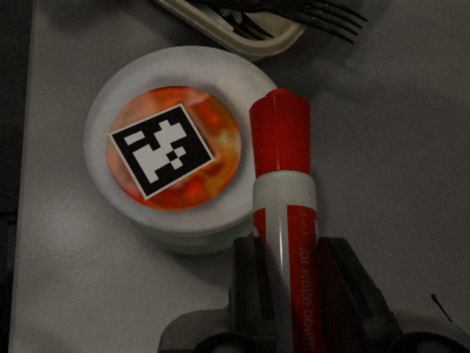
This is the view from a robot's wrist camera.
* **the round container distance (gripper tips):** 10.1cm
* **tool tip to the black fork at (292, 6):** 19.7cm
